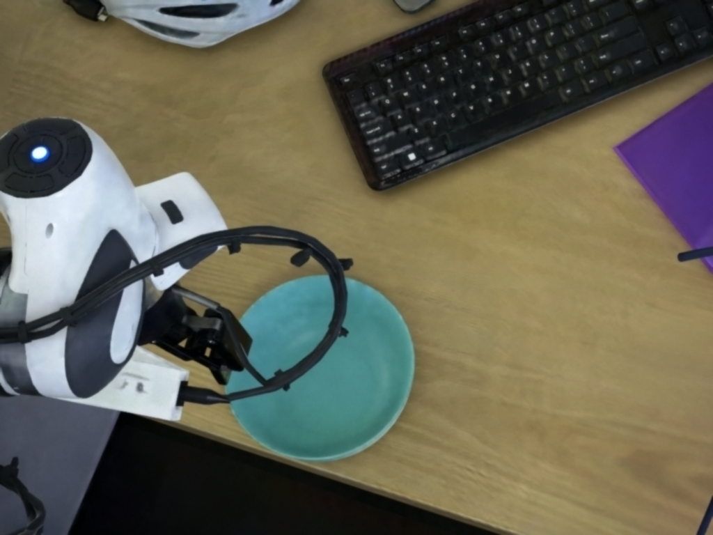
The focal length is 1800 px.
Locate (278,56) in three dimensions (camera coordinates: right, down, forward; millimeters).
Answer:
(-77, -208, 1773)

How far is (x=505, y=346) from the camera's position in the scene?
163.9cm

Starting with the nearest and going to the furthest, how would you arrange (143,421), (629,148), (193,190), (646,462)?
(193,190), (646,462), (629,148), (143,421)

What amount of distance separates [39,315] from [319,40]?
69.8cm

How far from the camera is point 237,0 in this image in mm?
1718

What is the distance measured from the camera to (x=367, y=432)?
63.66 inches

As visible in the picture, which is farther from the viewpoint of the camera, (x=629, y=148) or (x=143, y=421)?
(x=143, y=421)

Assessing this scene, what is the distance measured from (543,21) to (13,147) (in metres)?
0.698

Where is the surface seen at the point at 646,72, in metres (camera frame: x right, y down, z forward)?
(0.274, -0.184, 1.697)

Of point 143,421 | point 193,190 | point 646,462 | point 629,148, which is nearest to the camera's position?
point 193,190

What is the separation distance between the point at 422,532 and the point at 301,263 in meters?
1.235

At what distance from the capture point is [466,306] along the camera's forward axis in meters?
1.657

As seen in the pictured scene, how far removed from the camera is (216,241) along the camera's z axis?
1.151 m

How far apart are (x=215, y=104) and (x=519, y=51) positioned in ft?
0.991

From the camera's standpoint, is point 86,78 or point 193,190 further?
point 86,78

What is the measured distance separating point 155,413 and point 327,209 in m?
0.482

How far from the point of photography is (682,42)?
1.698m

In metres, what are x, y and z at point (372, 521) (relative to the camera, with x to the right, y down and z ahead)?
(0.021, 0.338, 2.392)

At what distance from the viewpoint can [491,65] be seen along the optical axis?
1.713 meters

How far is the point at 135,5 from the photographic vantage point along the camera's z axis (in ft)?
5.657

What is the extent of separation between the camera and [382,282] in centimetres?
167.6

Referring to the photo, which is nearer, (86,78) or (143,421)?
(86,78)

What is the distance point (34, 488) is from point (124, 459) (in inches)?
9.48
